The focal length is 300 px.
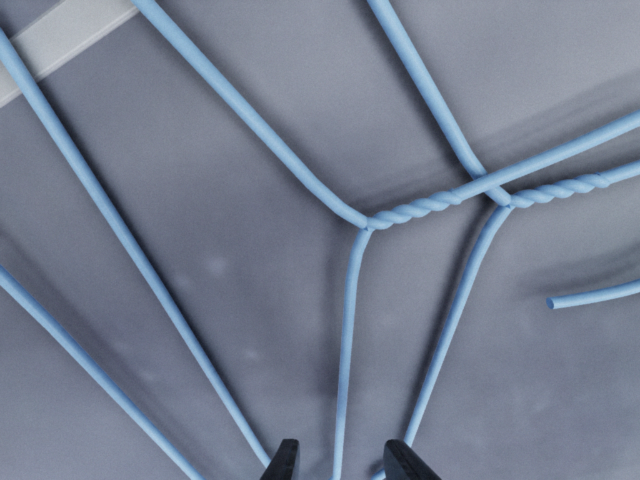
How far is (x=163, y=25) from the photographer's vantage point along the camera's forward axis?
0.065 m

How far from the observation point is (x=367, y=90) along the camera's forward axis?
0.080m

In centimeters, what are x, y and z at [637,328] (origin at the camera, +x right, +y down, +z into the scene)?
(11.8, 3.3, 11.3)

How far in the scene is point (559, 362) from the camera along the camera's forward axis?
12.1 cm

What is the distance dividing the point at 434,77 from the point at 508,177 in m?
0.032

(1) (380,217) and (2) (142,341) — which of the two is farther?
(2) (142,341)

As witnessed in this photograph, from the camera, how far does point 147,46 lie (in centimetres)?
7.6

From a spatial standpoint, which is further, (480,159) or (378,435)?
(378,435)

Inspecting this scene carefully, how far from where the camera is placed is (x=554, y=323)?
0.369 feet

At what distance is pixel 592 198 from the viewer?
0.091 m

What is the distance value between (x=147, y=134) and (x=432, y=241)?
0.091 metres

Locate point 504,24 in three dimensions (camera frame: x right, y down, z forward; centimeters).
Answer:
(4.4, -5.2, 7.3)

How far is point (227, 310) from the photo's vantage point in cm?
11.2

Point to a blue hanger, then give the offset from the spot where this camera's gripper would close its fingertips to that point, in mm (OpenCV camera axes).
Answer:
(40, 107), offset (-79, -99, -25)

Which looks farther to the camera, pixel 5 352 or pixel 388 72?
pixel 5 352

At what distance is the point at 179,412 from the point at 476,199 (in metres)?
0.151

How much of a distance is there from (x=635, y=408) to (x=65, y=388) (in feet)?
0.817

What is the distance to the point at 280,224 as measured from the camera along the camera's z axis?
97mm
